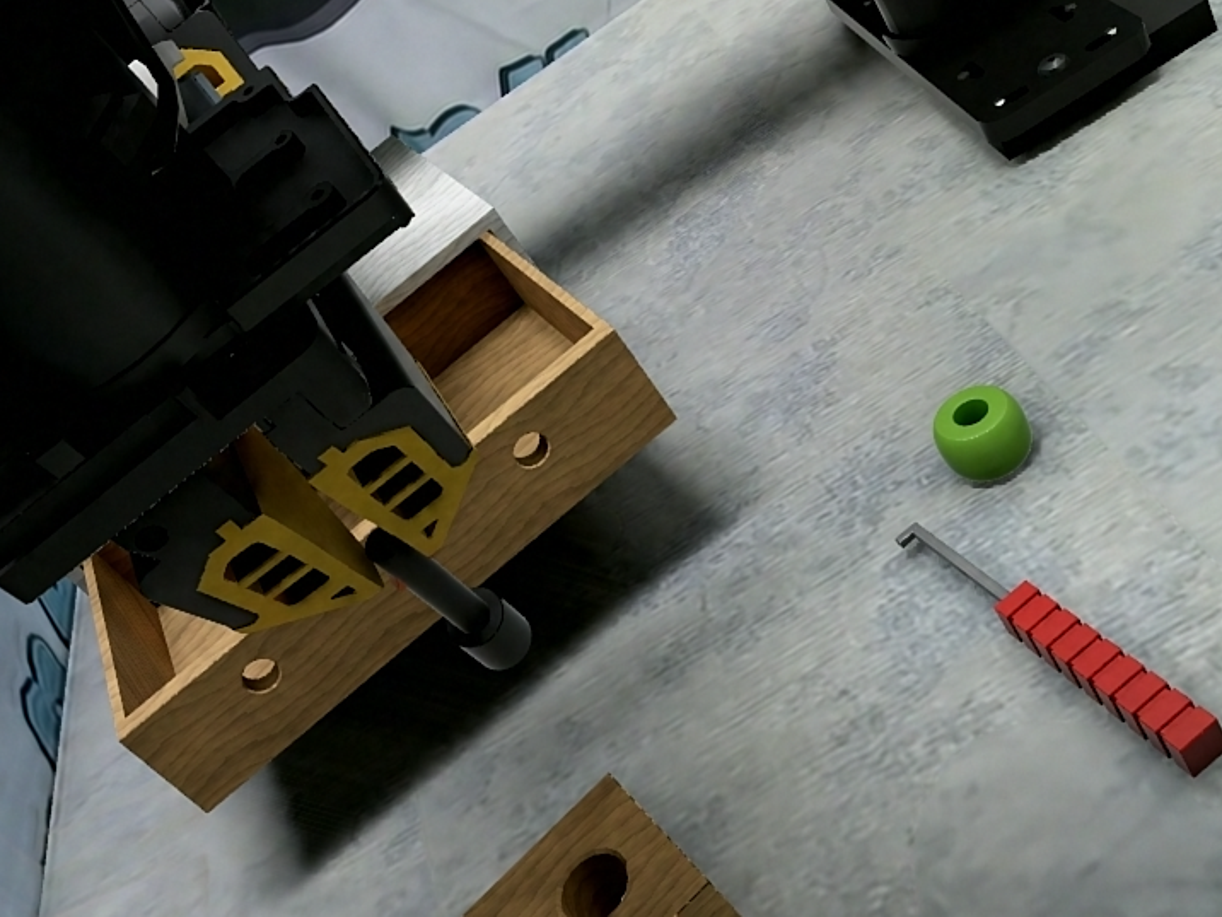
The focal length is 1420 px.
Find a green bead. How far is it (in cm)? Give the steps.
Location: (975, 453)
Edge pixels: (961, 391), (1003, 476)
Apparent size = √((1003 − 961)² + (476 − 391)²) = 95 px
Real size ≈ 3.0 cm
Distance = focal length × real size ÷ apparent size = 1420 × 3.0 ÷ 95 = 44.8 cm
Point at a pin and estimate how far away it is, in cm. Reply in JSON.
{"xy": [485, 612], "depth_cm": 34.9}
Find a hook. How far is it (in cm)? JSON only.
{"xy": [1041, 620], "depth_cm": 38.3}
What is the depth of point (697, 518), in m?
0.509
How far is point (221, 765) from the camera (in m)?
0.450
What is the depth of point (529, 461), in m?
0.456
